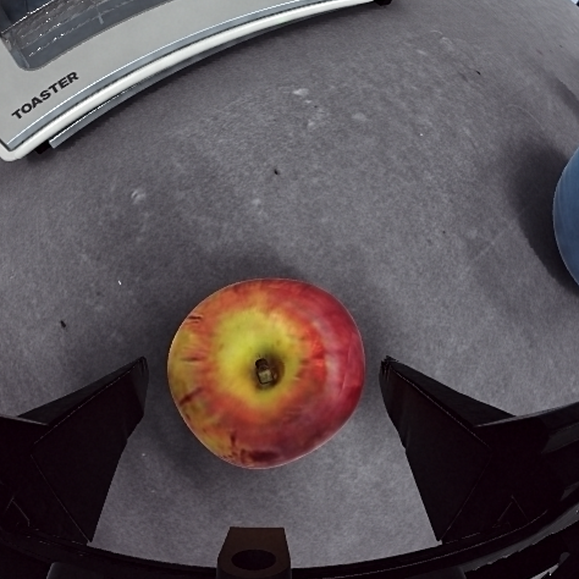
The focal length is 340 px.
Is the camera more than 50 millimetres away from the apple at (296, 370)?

Yes.

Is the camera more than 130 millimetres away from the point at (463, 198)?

Yes.

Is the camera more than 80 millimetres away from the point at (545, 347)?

Yes.

